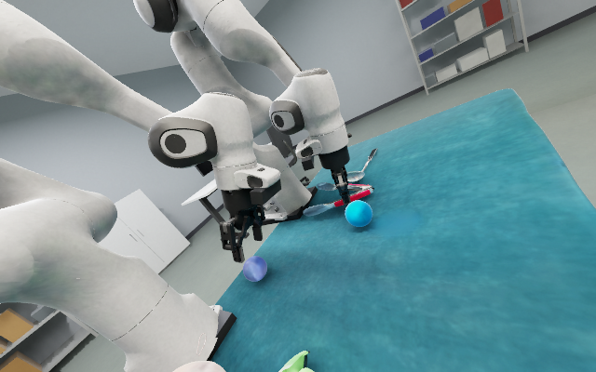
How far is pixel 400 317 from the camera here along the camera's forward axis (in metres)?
0.30

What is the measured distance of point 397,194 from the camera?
54.1 cm

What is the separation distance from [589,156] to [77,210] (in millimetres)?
2101

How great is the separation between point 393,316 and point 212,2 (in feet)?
2.18

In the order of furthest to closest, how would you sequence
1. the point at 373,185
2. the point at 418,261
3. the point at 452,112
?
the point at 452,112 → the point at 373,185 → the point at 418,261

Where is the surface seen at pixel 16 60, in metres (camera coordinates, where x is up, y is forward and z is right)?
(0.164, 0.278, -0.368)

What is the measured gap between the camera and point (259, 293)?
0.50 metres

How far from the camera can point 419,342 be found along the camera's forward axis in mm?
265

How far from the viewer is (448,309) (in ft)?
0.91

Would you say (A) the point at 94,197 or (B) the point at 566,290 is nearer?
(B) the point at 566,290

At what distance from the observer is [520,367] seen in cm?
20.7

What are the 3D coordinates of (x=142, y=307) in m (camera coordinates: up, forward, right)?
(-0.204, 0.357, -0.262)

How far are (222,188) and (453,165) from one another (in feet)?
1.78

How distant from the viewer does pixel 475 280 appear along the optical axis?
11.39 inches

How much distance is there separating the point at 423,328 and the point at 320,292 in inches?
7.11

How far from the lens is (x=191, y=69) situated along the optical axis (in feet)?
1.96

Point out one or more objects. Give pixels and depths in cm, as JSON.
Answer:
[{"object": "silver ladle", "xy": [352, 176], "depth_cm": 68.2}, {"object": "purple ball", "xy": [253, 272], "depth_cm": 51.5}, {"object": "blue ball", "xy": [359, 210], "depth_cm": 47.5}]

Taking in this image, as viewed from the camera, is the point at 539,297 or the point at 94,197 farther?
the point at 94,197
